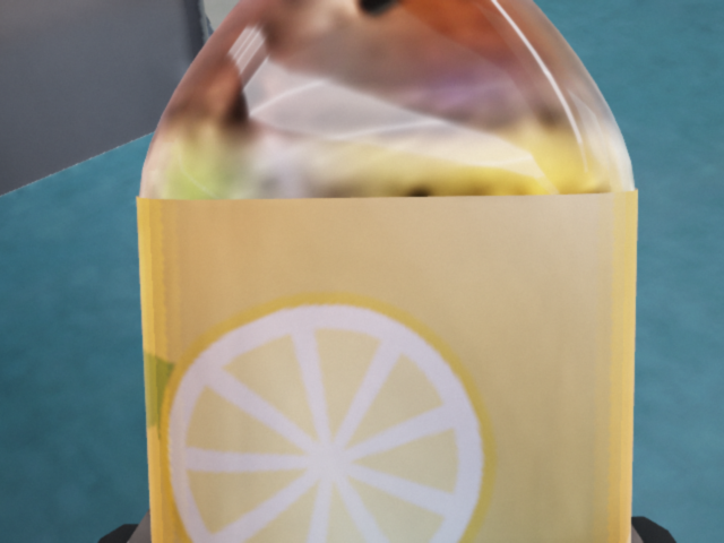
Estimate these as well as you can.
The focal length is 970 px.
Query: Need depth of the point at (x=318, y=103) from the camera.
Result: 10.5 centimetres
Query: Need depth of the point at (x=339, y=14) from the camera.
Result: 11.0 centimetres
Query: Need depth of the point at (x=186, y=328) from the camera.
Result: 10.7 centimetres
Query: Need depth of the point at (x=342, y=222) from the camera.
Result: 10.4 centimetres
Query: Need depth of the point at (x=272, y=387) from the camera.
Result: 10.6 centimetres
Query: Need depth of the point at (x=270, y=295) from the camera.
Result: 10.5 centimetres
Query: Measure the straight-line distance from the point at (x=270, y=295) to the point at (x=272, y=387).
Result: 1.0 centimetres
